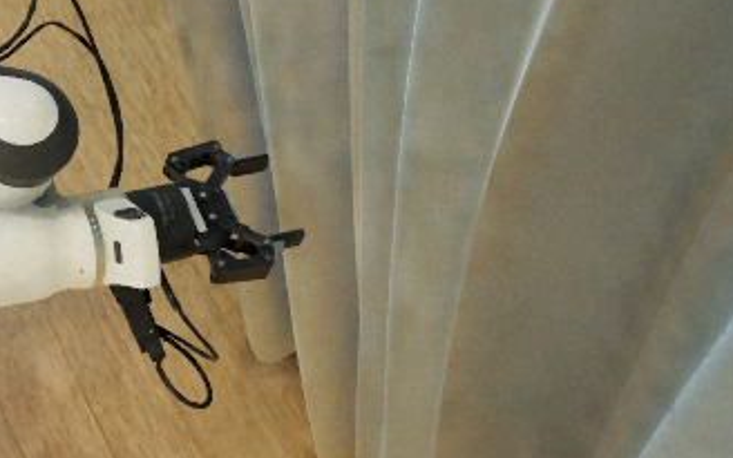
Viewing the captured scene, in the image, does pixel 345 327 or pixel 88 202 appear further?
pixel 345 327

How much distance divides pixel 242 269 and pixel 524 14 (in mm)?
686

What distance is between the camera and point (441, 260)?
99.4 cm

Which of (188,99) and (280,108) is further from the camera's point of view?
(188,99)

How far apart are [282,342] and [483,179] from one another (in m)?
1.547

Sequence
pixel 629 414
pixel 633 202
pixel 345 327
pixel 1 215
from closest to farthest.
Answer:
pixel 633 202, pixel 629 414, pixel 1 215, pixel 345 327

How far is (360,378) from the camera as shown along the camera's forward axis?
1.582 meters

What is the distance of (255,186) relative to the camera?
5.771 feet

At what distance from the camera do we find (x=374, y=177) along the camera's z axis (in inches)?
43.53

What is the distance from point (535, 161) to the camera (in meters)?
0.759

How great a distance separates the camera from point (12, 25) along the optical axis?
9.159 ft

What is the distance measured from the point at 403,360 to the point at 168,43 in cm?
167.9

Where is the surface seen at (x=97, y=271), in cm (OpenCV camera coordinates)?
(-24.6, 3.9, 126.3)

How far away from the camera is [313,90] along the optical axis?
118.2cm

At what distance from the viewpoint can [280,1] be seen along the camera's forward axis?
1.058 meters

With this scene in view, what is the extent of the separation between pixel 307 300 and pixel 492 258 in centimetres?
76.1

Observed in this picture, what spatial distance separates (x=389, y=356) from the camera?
124.0 centimetres

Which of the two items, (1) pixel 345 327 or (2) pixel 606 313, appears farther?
(1) pixel 345 327

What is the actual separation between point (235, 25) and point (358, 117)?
16.83 inches

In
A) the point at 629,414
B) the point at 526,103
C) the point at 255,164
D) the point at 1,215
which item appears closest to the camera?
the point at 526,103

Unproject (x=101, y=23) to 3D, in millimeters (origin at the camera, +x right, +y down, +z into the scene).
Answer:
(-534, -415, 2792)

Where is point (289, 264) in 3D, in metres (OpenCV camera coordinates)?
(-0.086, 0.040, 1.553)

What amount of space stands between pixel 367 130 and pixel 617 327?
235 mm
